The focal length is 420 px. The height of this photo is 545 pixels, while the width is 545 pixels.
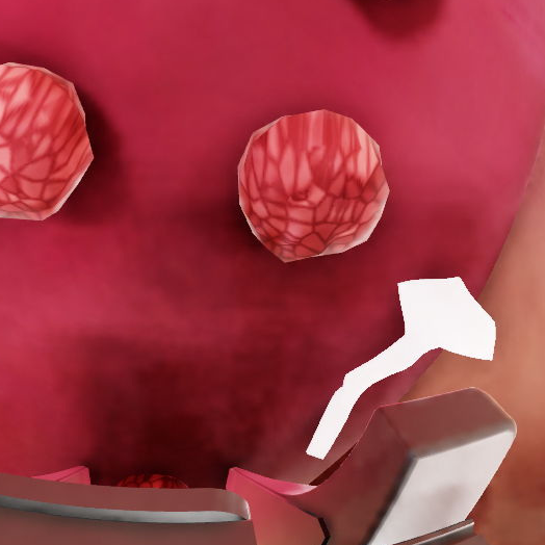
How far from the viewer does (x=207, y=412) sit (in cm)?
12.6

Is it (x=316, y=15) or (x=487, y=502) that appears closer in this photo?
(x=316, y=15)

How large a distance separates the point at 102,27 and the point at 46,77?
0.014 m

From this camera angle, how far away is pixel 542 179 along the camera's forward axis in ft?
0.359

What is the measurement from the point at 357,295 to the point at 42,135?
8.7cm

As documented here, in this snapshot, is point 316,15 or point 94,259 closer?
point 316,15

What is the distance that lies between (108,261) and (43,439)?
0.079 m

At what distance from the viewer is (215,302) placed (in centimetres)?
10.2

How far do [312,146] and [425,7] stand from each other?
43mm

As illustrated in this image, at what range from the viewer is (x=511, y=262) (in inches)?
4.71

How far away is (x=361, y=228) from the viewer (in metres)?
0.077

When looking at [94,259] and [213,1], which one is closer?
[213,1]

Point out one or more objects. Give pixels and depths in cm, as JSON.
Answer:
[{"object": "white scrap", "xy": [464, 330], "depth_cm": 10.9}]

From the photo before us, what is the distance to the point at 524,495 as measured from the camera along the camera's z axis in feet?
0.322

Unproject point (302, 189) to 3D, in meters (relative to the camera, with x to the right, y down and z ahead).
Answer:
(0.005, -0.013, 0.067)

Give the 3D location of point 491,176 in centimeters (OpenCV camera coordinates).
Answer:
(6.3, -2.3, 10.6)

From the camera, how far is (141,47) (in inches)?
2.40

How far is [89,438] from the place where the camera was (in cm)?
12.3
